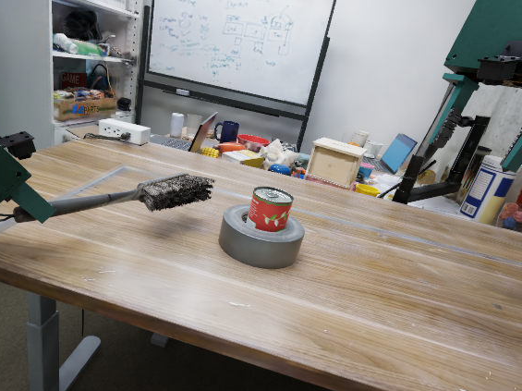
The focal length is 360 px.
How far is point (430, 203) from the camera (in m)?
1.384
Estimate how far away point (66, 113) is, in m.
2.024
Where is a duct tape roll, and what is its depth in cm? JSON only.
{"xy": [250, 252], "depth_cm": 54.9}
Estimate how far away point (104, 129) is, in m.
1.071
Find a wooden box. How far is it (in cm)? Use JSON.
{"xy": [326, 156], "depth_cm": 111.1}
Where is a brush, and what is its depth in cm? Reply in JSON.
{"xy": [151, 193], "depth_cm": 53.3}
